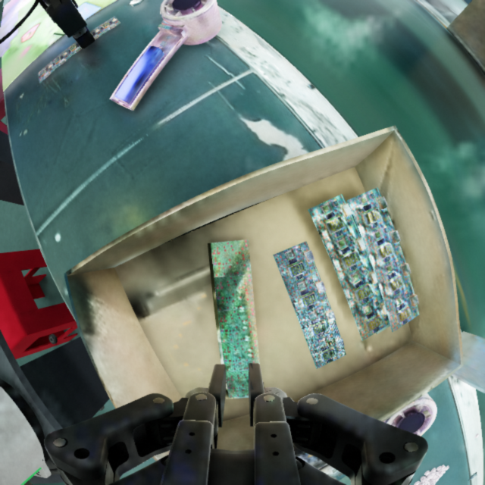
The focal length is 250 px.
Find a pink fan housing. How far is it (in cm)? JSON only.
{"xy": [183, 26], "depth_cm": 17.8}
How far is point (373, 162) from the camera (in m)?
0.171
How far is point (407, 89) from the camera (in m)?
0.223
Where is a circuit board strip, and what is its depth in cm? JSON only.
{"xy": [226, 301], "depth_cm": 20.0}
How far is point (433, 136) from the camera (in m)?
0.221
